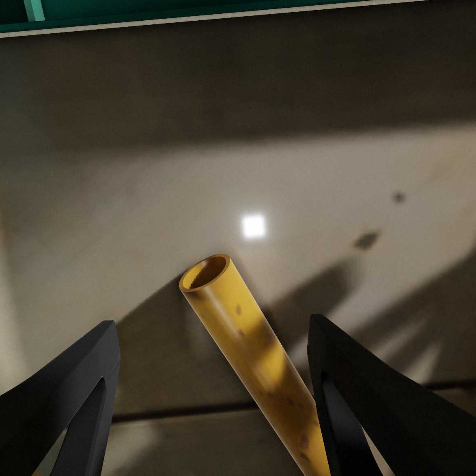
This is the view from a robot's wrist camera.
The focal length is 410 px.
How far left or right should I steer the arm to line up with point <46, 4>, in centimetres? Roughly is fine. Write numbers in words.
left by four centimetres
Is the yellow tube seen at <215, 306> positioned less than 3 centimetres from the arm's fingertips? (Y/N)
Y
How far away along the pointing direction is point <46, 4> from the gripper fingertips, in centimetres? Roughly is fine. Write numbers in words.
four centimetres
